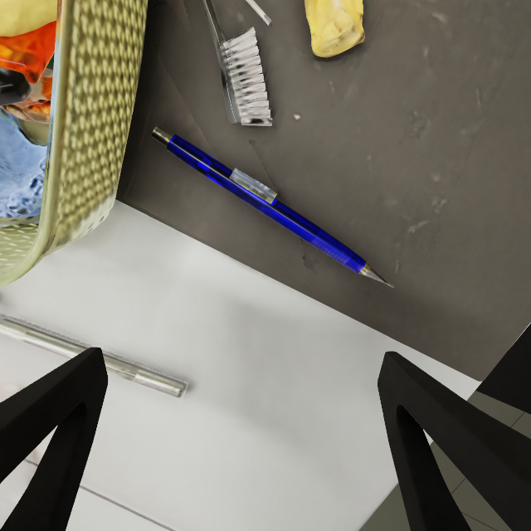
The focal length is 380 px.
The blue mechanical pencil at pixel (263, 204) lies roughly 3.7 in from the fingertips.
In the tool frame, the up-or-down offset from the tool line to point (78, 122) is 2.4 in up.
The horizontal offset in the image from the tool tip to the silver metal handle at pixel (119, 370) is 3.0 in to the left.
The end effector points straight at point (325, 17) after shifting 1.3 in to the right and 3.6 in up.
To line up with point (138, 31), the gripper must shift left.
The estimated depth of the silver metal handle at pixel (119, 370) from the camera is 8.6 in.
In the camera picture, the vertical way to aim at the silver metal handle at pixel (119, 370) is down.
